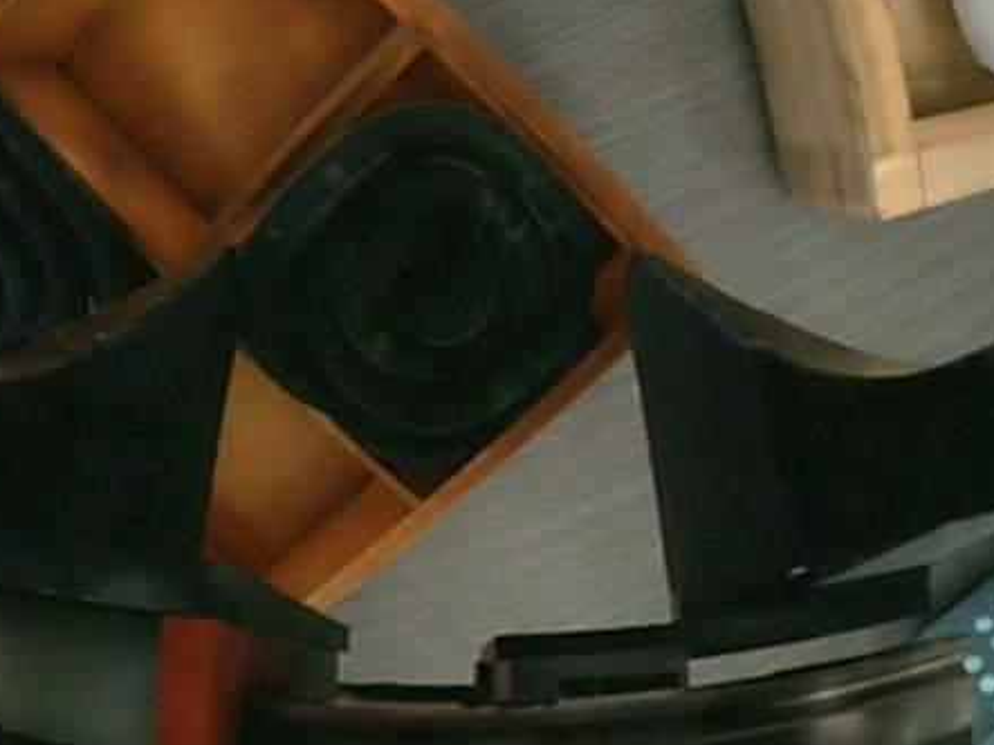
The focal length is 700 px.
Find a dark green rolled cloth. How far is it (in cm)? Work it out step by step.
Position in the image: (418, 409)
Edge pixels: (285, 392), (551, 170)
Apparent size = sqrt((551 - 285)^2 + (392 - 170)^2) = 346 px
Physical size: about 7.8 cm
Distance from the camera = focal length * physical size / apparent size = 700 * 7.8 / 346 = 15.8 cm
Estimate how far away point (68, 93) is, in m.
0.183
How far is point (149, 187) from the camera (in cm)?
18.3
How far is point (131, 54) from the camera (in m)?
0.189
